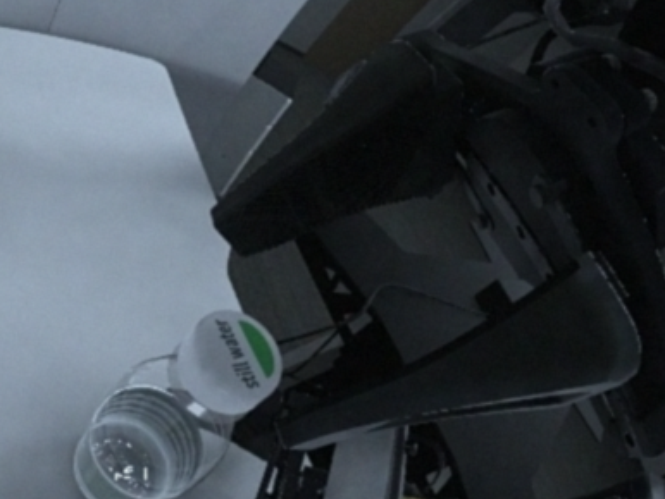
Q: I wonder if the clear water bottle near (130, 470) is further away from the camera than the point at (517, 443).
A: No.
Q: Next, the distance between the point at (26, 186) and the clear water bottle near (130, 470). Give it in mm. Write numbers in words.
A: Two hundred ninety-four millimetres.
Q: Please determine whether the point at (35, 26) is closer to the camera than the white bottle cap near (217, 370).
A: No.
